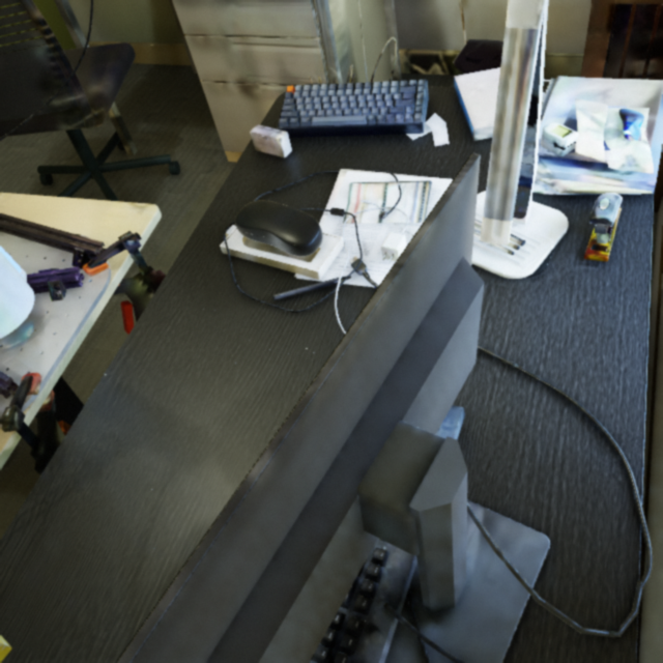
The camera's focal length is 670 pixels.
Report the depth value at the black cable located at (x=630, y=615). Answer: Around 71.1 cm
Camera-to-black rounded block located at (x=270, y=228) range? Answer: Around 114.9 cm
What depth would a depth sensor at the camera report for the blue grey keyboard located at (x=380, y=97)? Answer: Around 137.8 cm
i need the depth for the black swivel chair located at (x=88, y=107) Answer: Around 205.7 cm
Check: the desk lamp located at (x=525, y=32) nearer than 200 cm to camera? Yes or no? Answer: Yes
So how far is the black swivel chair located at (x=88, y=107) from the black rounded block located at (x=270, y=228)? Answer: Around 122.4 cm
